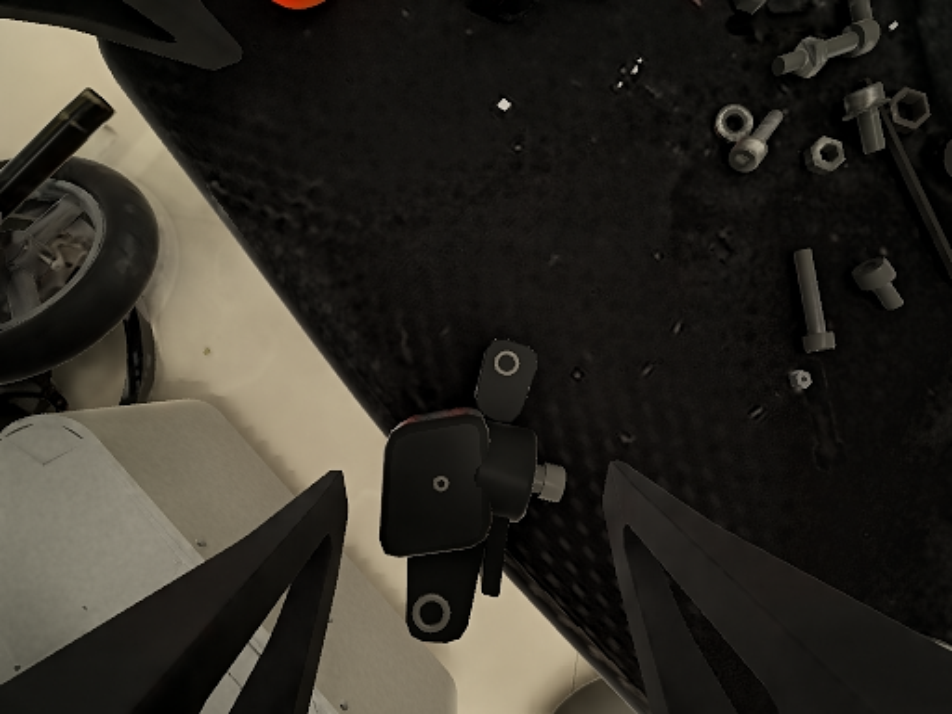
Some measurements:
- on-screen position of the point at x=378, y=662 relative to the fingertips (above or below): below
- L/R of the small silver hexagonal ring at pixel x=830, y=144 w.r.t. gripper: right
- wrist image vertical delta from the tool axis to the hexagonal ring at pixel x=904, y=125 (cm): up: 7.8
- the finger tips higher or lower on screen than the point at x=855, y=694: higher
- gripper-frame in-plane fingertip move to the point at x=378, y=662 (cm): left: 9.0; down: 38.4
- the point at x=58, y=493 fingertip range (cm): 40.4
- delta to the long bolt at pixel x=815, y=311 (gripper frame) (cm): right: 10.9; up: 2.5; forward: 4.9
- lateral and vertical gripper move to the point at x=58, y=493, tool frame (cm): left: 31.5; down: 17.5
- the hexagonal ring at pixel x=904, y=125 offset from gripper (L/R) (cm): right: 14.3
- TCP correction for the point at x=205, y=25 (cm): left: 6.7; up: 10.1
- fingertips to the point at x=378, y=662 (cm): 42.9
